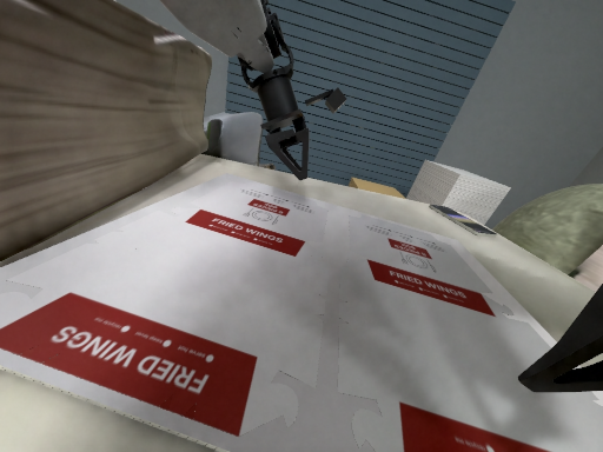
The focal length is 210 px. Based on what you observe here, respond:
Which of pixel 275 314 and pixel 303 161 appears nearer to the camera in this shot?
pixel 275 314

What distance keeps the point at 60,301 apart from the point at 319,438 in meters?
0.193

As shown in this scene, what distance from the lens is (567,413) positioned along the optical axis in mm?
168

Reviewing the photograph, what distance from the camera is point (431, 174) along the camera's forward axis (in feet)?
5.454

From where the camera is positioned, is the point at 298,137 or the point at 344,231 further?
the point at 344,231

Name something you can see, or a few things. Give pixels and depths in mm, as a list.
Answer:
- black smartphone (471, 227): 536 mm

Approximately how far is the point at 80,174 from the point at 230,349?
0.241 meters

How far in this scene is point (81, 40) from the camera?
194mm

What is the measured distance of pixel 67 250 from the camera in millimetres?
191

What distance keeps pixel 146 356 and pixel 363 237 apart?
11.90 inches

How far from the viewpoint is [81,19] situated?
18.9 centimetres

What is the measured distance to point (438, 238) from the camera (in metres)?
0.429

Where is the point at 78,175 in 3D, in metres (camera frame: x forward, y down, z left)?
(0.223, -0.052, 0.232)

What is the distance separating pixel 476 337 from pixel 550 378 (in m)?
0.097

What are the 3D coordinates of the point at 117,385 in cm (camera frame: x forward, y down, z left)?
(11.9, 8.8, 10.2)

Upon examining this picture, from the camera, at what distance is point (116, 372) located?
0.406 ft

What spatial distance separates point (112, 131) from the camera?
0.253 meters
